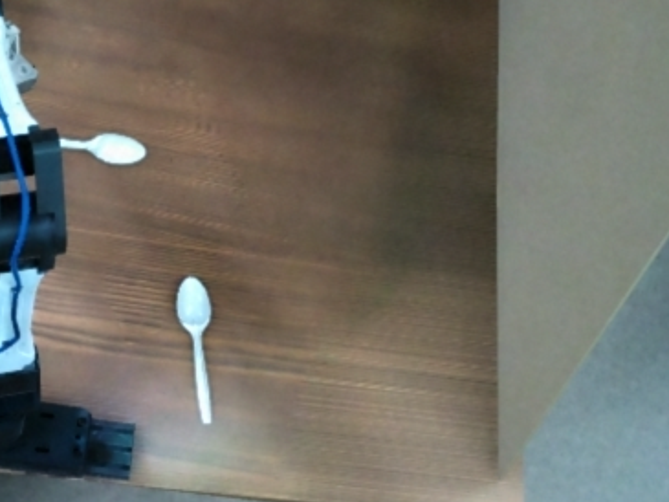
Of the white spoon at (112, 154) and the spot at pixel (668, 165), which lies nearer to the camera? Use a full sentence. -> Of the white spoon at (112, 154) and the spot at pixel (668, 165), the one in front from the camera's view is the spot at pixel (668, 165).
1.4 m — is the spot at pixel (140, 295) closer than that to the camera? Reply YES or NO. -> NO
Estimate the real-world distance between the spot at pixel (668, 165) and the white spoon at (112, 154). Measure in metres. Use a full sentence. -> As the crow flies, the spot at pixel (668, 165) to the white spoon at (112, 154) is 0.80 m.
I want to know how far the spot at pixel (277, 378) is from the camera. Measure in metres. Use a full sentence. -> The distance from the camera to the spot at pixel (277, 378) comes out to 2.72 m.
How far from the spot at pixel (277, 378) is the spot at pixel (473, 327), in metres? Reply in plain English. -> Straight-line distance, the spot at pixel (473, 327) to the spot at pixel (277, 378): 0.24 m.
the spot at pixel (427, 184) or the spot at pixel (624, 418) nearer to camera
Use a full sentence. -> Between the spot at pixel (427, 184) and the spot at pixel (624, 418), the one that comes first in depth is the spot at pixel (427, 184).
